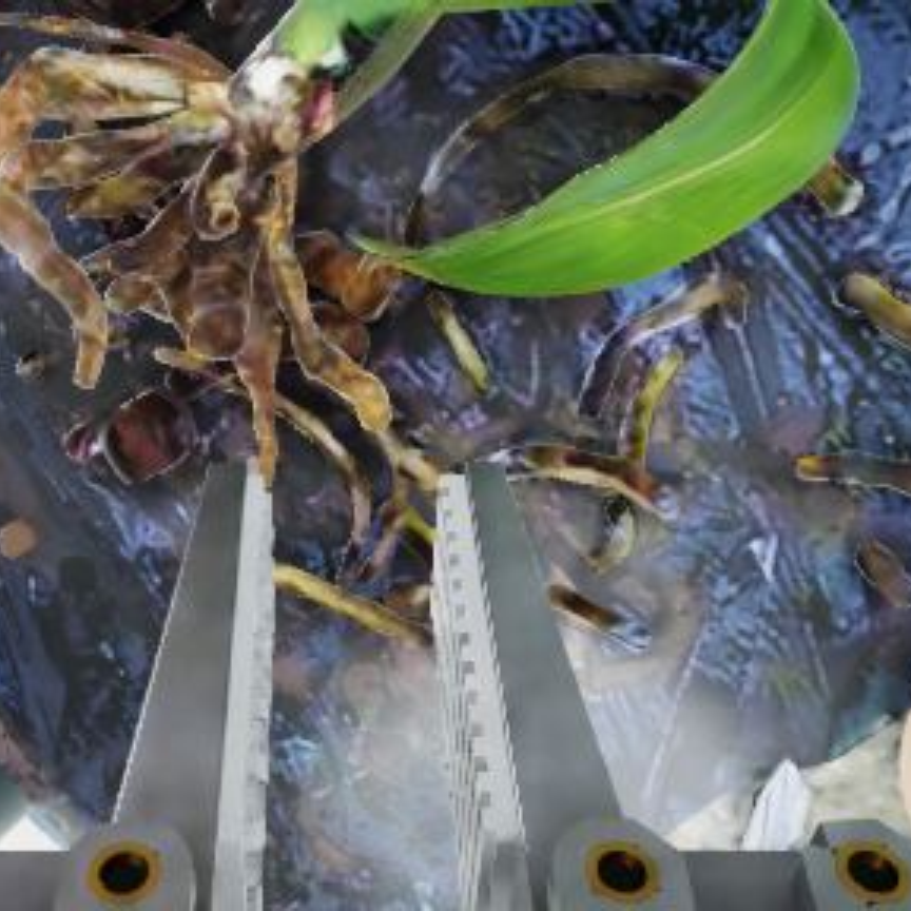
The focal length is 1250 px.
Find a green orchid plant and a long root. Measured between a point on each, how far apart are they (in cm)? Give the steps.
Green orchid plant: pixel (229, 292), depth ≈ 28.1 cm
Long root: pixel (656, 71), depth ≈ 28.7 cm
Offset across the image ≈ 11.1 cm
Depth offset = 28.7 − 28.1 = 0.6 cm
Straight-line distance = √(offset across the image² + depth offset²) = √(11.1² + 0.6²) = 11.1 cm
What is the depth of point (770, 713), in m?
0.313
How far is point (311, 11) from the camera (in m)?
0.261
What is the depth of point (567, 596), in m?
0.311
